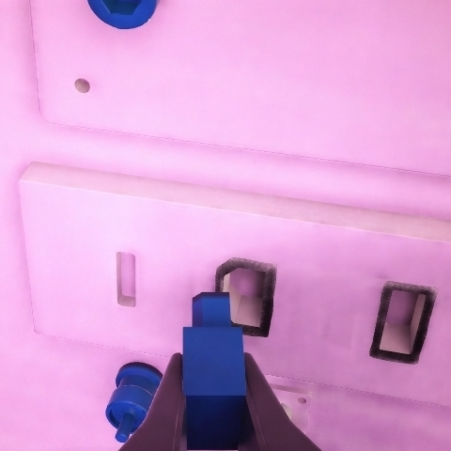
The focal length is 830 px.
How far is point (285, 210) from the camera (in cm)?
18.4
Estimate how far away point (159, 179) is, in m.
0.193
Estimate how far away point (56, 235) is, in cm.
19.8
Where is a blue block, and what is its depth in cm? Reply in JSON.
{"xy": [215, 377], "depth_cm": 15.7}
